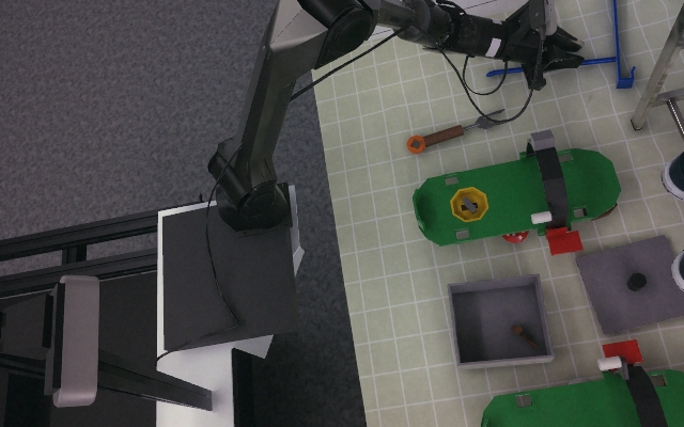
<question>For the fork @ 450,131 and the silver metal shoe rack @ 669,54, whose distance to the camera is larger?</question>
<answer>the fork</answer>
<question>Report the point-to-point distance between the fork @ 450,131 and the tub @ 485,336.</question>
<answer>~323mm</answer>
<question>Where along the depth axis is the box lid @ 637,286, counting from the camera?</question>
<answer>~807mm</answer>
